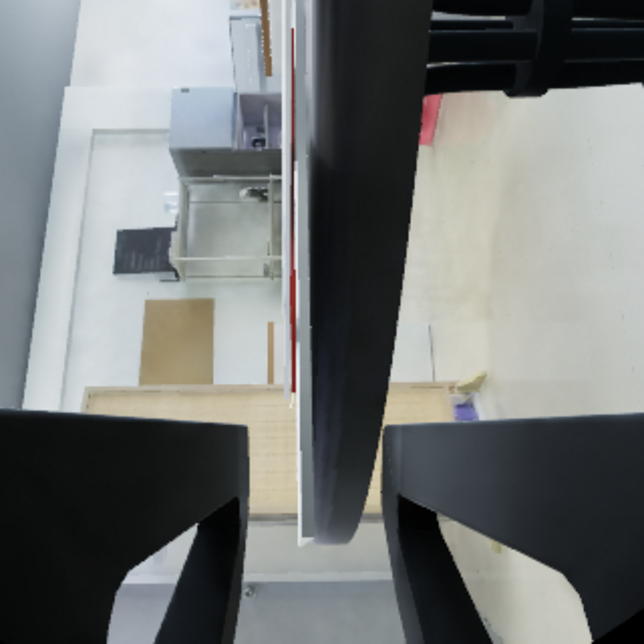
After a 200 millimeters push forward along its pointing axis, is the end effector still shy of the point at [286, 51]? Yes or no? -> no
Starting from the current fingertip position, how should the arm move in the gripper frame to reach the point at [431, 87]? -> right by 101 millimeters, up by 147 millimeters, forward by 358 millimeters
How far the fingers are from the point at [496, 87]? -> 417 millimeters
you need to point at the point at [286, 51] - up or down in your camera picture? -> up
